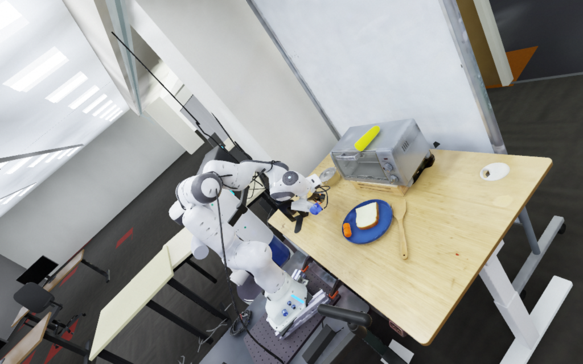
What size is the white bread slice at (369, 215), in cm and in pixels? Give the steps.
Real size ≈ 10.9 cm
Edges: (356, 215), (379, 215)
Apparent size = 379 - 356 = 23 px
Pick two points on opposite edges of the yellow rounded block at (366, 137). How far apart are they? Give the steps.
Real size ≈ 14.4 cm
Edges: (356, 148), (379, 126)
Apparent size = √((379 - 356)² + (148 - 126)²) = 32 px
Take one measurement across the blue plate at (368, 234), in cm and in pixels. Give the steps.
Real size ≈ 24.3 cm
Edges: (348, 241), (387, 202)
Apparent size = √((387 - 348)² + (241 - 202)²) = 55 px
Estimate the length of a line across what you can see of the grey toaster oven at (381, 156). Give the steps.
Real size ≈ 43.5 cm
Edges: (334, 163), (429, 150)
Apparent size = √((429 - 334)² + (163 - 150)²) = 96 px
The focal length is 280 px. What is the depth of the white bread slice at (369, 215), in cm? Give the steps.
Distance from the camera = focal length × real size / apparent size = 280 × 10.9 / 23 = 132.7 cm
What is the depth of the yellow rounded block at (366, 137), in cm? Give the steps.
Distance from the camera = focal length × real size / apparent size = 280 × 14.4 / 32 = 126.0 cm
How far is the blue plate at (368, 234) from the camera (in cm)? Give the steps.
Distance from the camera = focal length × real size / apparent size = 280 × 24.3 / 55 = 123.7 cm
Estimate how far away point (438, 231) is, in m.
1.025
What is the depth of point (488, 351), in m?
1.369
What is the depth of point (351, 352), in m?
1.774
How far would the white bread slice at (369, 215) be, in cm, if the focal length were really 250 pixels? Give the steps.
Distance from the camera = focal length × real size / apparent size = 250 × 10.9 / 23 = 118.5 cm
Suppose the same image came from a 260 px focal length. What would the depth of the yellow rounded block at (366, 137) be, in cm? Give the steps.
Distance from the camera = focal length × real size / apparent size = 260 × 14.4 / 32 = 117.0 cm
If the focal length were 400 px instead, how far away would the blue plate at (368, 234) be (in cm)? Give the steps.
Distance from the camera = focal length × real size / apparent size = 400 × 24.3 / 55 = 176.7 cm
